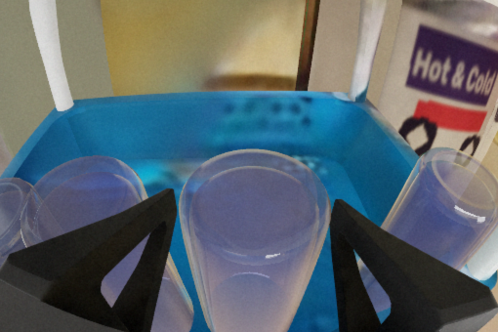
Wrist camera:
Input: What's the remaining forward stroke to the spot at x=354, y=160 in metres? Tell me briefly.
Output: Approximately 0.188m.
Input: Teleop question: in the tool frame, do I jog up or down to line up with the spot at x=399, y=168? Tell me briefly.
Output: It's down.
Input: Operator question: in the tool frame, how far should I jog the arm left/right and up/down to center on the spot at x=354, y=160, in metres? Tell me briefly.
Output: Move 0.111m right and 0.091m down.
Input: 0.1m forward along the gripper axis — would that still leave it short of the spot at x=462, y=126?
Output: yes
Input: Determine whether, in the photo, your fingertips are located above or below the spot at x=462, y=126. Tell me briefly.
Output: In the photo, the fingertips are below the spot at x=462, y=126.
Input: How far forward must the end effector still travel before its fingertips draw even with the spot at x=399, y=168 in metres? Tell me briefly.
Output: 0.116m along the approach axis.
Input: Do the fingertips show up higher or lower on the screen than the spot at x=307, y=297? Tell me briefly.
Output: The fingertips are higher in the photo.
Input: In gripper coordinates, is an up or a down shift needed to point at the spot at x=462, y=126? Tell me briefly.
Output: Go down.
